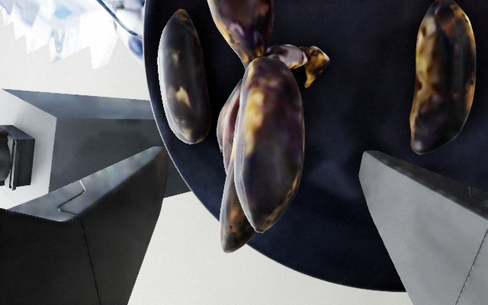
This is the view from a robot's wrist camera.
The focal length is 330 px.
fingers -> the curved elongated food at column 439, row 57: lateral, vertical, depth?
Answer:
Shift 85mm right, 25mm up and 58mm forward.
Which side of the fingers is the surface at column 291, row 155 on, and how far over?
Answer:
Roughly 12mm right.
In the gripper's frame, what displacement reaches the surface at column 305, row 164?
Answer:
Move the gripper 34mm right, 49mm down and 92mm forward.
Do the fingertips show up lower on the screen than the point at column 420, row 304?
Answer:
No.
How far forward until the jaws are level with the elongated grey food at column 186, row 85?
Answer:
Around 127mm forward.
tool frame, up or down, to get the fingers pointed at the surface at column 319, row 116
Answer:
Shift down.
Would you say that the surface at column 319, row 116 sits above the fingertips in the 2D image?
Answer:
Yes.
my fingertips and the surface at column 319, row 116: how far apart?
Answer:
I estimate 108mm.
